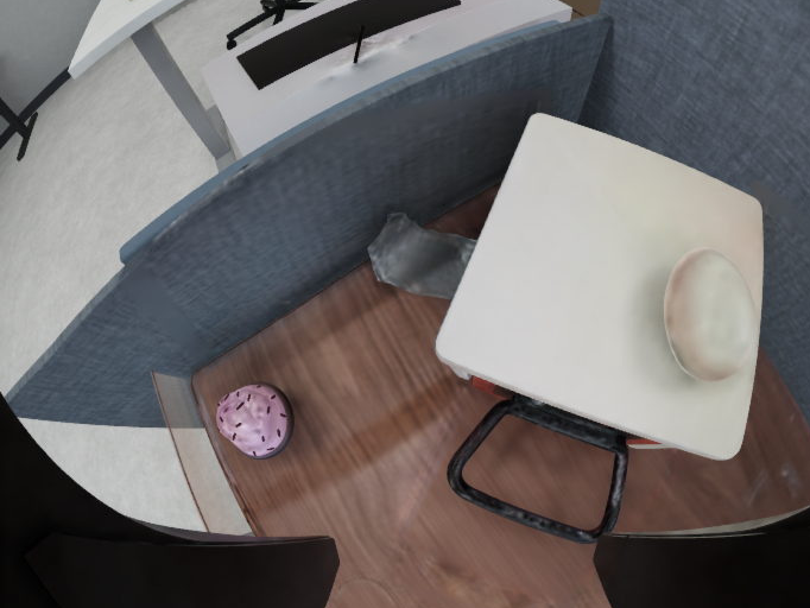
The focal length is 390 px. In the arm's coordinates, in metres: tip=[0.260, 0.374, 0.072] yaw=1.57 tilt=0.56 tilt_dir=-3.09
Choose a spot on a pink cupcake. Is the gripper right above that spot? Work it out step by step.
Pink cupcake: at (264, 430)
Spot straight below the gripper: (469, 493)
Gap right in the image: about -0.116 m
Gap up in the image: about 0.034 m
Image right, in the arm's axes = (cos(yaw), sin(yaw)) = (cos(1.57), sin(1.57)) = (0.001, 1.000)
Image up, in the arm's axes = (-sin(yaw), cos(yaw)) = (-1.000, 0.001)
Move = gap right * image right + gap up * image up = -0.116 * (0.001, 1.000) + 0.034 * (-1.000, 0.001) = (-0.034, -0.116) m
Goal = tip + move = (0.260, 0.374) + (-0.034, -0.116) = (0.226, 0.258) m
Distance to move = sqrt((-0.034)^2 + (-0.116)^2) = 0.121 m
Lined up (within 0.02 m)? 0.121 >= 0.02, so no
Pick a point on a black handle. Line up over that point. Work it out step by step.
Black handle: at (539, 415)
Spot straight below the gripper: (469, 493)
Gap right in the image: about 0.037 m
Gap up in the image: about 0.047 m
Image right, in the arm's axes = (cos(yaw), sin(yaw)) = (cos(1.57), sin(1.57)) = (0.001, 1.000)
Image up, in the arm's axes = (-sin(yaw), cos(yaw)) = (-1.000, 0.001)
Move = gap right * image right + gap up * image up = 0.037 * (0.001, 1.000) + 0.047 * (-1.000, 0.001) = (-0.047, 0.037) m
Goal = tip + move = (0.260, 0.374) + (-0.047, 0.037) = (0.213, 0.411) m
Distance to move = sqrt((-0.047)^2 + 0.037^2) = 0.060 m
Lined up before the move (within 0.02 m)? 0.060 >= 0.02, so no
